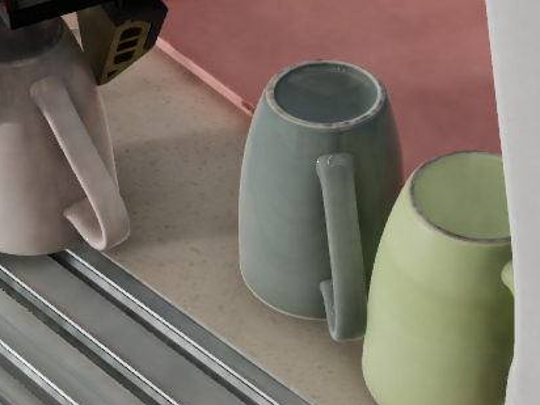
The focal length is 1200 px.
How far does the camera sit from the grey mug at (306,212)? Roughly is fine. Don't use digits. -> Fifty-two centimetres
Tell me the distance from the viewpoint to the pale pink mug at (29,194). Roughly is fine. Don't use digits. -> Fifty-seven centimetres
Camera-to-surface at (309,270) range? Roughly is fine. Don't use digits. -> Fifty-four centimetres
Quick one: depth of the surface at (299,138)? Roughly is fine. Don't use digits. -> Fifty-one centimetres
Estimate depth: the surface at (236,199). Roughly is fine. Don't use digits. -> Sixty-three centimetres
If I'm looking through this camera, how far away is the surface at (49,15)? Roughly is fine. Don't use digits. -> Fifty-one centimetres
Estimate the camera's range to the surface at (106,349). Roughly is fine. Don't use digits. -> Fifty-five centimetres
